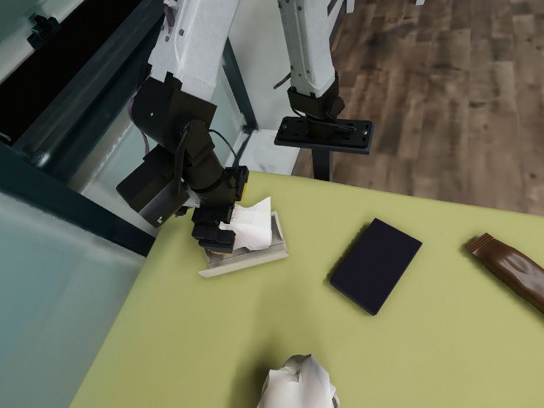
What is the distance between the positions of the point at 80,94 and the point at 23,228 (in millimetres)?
373

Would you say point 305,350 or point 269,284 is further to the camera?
point 269,284

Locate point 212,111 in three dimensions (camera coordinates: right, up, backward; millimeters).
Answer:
(-68, 102, -264)

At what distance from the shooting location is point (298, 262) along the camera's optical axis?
18.88 inches

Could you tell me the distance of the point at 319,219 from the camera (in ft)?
1.679

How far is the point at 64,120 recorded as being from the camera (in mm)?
552

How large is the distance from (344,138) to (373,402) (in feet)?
1.495

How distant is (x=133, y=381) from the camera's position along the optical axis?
1.410 feet

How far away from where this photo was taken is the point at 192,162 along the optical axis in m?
0.269

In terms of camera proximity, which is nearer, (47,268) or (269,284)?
(269,284)

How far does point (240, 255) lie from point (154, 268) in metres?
0.199

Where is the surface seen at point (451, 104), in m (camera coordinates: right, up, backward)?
(0.957, 0.548, -1.487)

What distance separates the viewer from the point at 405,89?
5.239 ft

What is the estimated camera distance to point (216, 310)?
1.519ft

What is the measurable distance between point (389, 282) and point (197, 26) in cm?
42.4

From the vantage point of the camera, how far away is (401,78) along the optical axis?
1644 millimetres

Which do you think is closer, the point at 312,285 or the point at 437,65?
the point at 312,285
